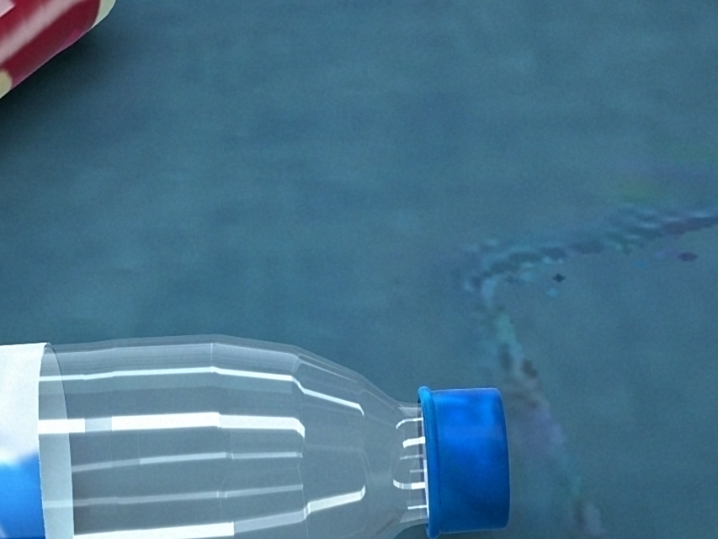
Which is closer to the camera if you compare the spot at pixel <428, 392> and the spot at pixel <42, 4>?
spot at pixel <428, 392>
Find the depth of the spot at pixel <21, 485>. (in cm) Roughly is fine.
47
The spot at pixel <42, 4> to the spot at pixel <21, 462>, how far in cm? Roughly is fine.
18
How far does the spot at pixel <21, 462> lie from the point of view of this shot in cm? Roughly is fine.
47
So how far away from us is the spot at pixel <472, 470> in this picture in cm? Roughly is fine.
49
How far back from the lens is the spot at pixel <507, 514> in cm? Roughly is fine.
50
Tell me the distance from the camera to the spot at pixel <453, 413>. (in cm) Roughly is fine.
49
